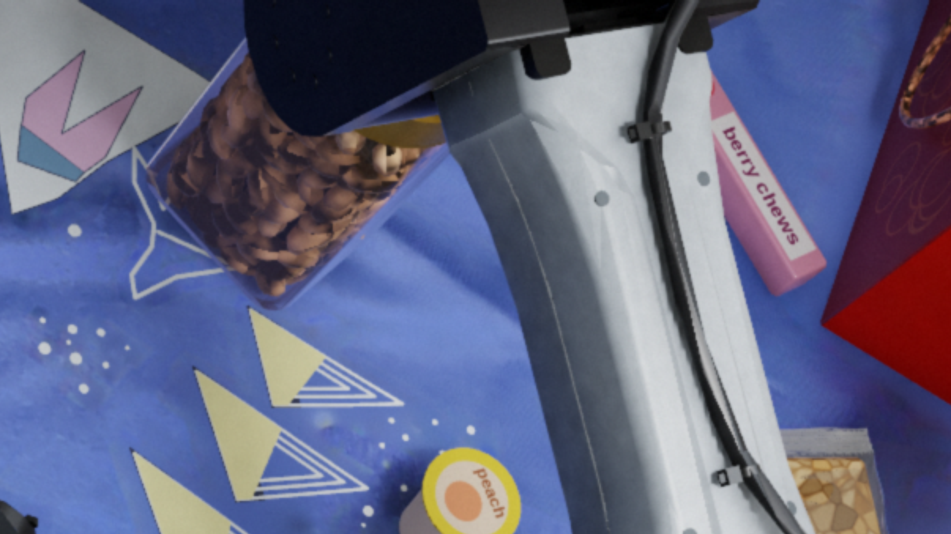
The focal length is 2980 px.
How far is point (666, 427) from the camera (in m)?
0.781
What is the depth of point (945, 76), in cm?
126.2
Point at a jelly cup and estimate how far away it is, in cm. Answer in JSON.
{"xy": [464, 503], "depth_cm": 109.0}
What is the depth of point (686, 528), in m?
0.780
